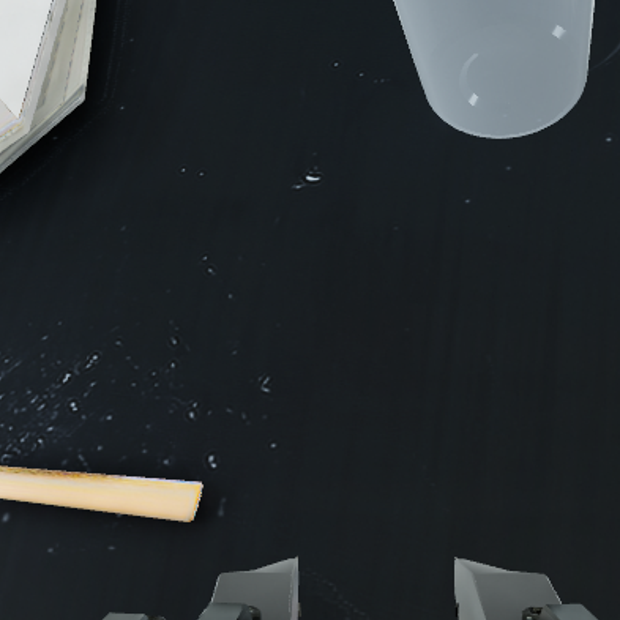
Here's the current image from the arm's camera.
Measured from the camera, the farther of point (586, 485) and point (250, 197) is point (250, 197).
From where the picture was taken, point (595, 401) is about 36.8cm away.
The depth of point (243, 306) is 41.0cm.
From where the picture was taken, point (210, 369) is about 40.0cm away.
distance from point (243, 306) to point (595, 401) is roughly 12.5cm
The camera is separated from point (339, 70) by 45.5cm.
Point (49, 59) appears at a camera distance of 45.7cm.
